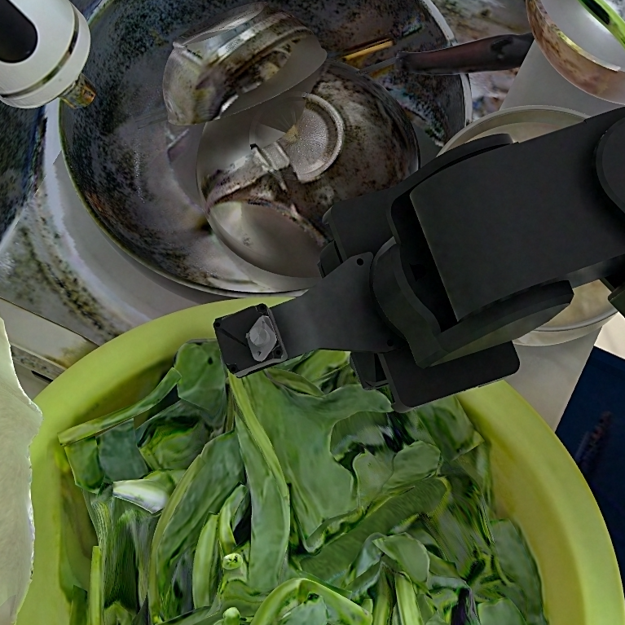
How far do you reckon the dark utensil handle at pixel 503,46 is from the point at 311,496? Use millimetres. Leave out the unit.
455
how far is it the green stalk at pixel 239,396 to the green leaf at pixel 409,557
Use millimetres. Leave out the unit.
117
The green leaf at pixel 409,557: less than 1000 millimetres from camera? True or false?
True.
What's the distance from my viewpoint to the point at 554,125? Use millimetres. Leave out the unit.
885
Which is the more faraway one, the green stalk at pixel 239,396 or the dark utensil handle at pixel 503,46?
dark utensil handle
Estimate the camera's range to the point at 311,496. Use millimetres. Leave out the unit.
719
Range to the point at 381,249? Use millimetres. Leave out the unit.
660
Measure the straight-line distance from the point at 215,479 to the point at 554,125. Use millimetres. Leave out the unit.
329
